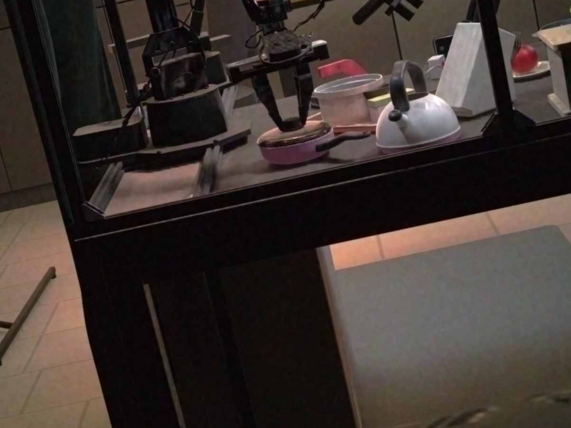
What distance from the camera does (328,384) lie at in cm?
268.6

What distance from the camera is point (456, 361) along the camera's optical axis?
125.54 inches

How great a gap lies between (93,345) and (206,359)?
1.713 feet

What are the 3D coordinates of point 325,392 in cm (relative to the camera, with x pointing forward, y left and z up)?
(269.0, -7.8, -34.8)

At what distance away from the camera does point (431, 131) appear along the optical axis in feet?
6.36

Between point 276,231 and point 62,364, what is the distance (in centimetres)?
201.3

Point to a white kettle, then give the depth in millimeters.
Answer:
(396,132), 1946 millimeters

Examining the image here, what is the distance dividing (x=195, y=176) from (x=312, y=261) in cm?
54.9

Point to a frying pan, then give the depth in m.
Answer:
(282, 154), 2.025 m

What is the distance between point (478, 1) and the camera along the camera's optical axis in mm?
1820

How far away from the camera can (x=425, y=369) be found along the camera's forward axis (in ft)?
10.45

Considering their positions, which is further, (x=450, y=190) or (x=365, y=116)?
(x=365, y=116)

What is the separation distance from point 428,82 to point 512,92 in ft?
1.17

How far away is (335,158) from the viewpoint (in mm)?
2027

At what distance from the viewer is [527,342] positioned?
3.20 metres

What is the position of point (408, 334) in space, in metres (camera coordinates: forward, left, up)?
(3.421, -0.305, -0.300)

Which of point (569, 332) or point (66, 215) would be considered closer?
point (66, 215)

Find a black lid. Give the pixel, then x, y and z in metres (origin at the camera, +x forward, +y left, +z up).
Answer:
(319, 129), at (2.040, -0.050, 0.125)

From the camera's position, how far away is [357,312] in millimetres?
3669

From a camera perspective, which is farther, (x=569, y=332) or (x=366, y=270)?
(x=366, y=270)
